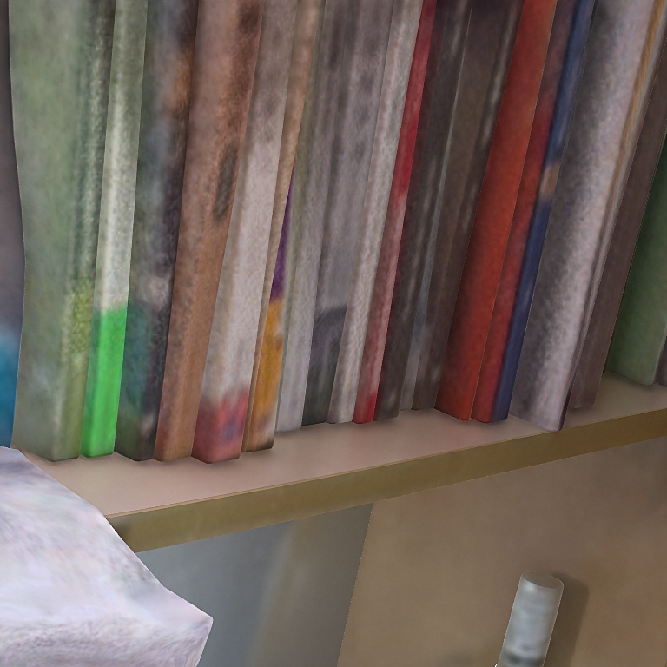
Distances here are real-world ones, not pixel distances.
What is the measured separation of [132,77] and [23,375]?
15.0 centimetres

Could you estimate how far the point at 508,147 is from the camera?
3.672 ft

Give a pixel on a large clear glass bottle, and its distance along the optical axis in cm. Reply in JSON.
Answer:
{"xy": [525, 626], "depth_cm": 141.6}

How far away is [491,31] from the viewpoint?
1.09 metres

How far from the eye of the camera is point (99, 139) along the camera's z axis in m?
0.90

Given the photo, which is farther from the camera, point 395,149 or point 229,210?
point 395,149

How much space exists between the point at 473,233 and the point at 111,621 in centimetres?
42.5

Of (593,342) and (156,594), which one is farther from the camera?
(593,342)

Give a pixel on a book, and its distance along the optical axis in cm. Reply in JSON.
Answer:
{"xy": [556, 321], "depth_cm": 117.6}

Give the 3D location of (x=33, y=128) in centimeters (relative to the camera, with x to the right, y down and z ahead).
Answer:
(-13.4, -9.1, 90.2)

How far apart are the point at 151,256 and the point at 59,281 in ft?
0.16

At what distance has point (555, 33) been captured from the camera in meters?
1.10

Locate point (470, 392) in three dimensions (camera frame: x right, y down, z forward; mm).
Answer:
(78, 34, 1159)

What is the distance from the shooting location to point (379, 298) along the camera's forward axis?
1089 mm

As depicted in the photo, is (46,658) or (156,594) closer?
(46,658)

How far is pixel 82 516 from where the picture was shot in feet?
2.82

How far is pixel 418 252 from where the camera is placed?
1102 mm

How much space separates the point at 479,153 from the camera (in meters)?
1.12

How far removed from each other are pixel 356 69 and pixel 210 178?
0.13 m
